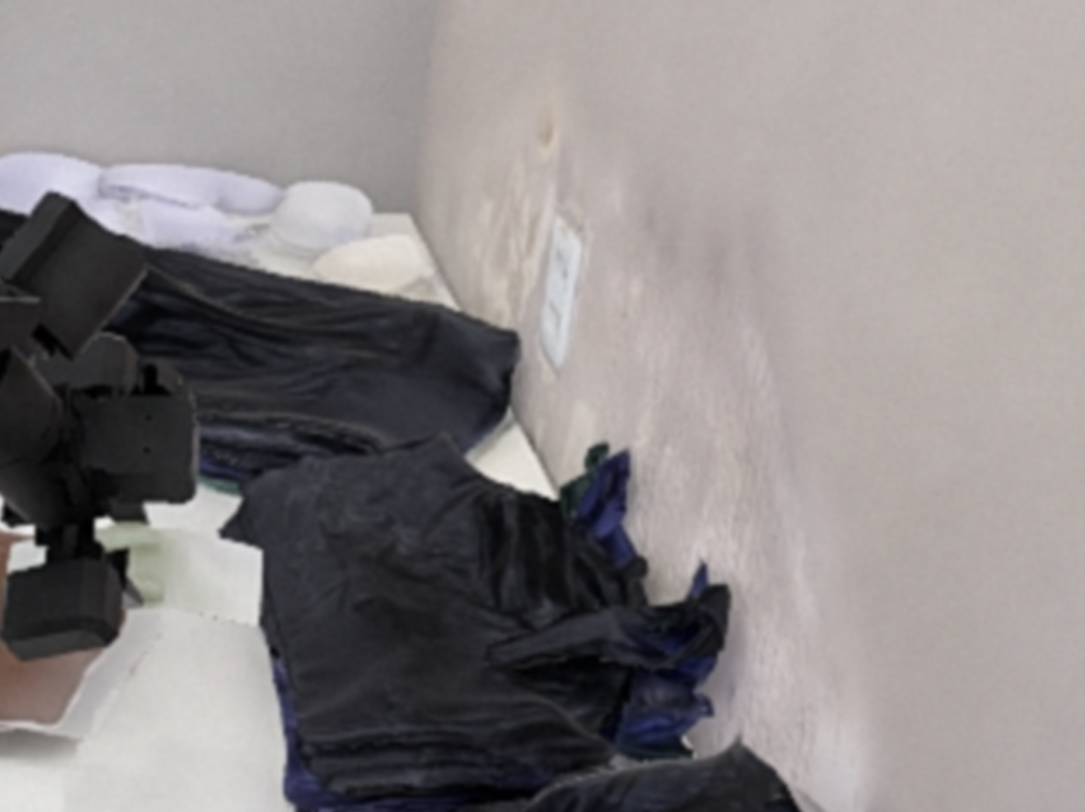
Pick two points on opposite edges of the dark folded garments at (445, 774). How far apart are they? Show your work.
Actual size: about 14.8 cm
Edge pixels: (304, 763), (545, 783)
Apparent size = sqrt((545 - 304)^2 + (783 - 763)^2) = 242 px
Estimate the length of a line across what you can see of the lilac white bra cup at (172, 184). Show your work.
Actual size: about 19.5 cm
Edge pixels: (98, 175), (278, 199)
Apparent size = sqrt((278 - 98)^2 + (199 - 175)^2) = 182 px
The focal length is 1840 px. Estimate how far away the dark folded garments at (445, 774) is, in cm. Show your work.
Depth = focal length * actual size / apparent size = 1840 * 14.8 / 242 = 112.5 cm
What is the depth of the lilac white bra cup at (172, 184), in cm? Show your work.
Depth = focal length * actual size / apparent size = 1840 * 19.5 / 182 = 197.1 cm
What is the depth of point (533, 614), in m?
1.296
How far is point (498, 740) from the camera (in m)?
1.123
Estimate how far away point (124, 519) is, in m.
1.059
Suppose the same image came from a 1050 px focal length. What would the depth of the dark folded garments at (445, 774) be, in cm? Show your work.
Depth = focal length * actual size / apparent size = 1050 * 14.8 / 242 = 64.2 cm
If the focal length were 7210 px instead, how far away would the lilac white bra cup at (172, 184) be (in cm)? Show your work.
Depth = focal length * actual size / apparent size = 7210 * 19.5 / 182 = 772.5 cm
